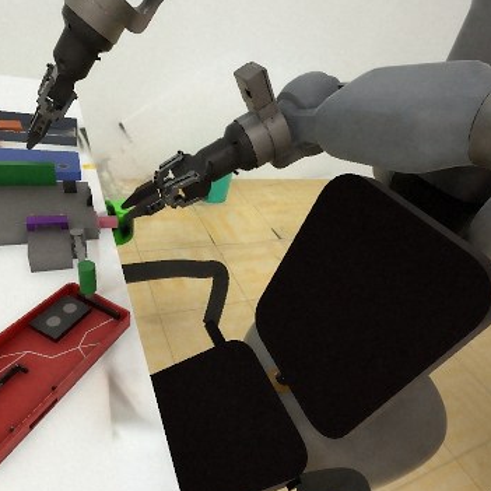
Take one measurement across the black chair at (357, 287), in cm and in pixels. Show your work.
True size ≈ 34.1 cm
Edges: (304, 221), (427, 374)
Size in the image = sqrt((427 - 304)^2 + (374 - 221)^2) = 196 px
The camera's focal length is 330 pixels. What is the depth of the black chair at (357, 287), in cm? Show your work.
Depth = focal length * true size / size in the image = 330 * 34.1 / 196 = 57.4 cm
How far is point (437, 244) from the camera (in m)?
0.456
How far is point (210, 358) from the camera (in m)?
0.761
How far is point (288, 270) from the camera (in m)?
0.718
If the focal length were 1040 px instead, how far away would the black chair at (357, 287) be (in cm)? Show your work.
Depth = focal length * true size / size in the image = 1040 * 34.1 / 196 = 180.9 cm
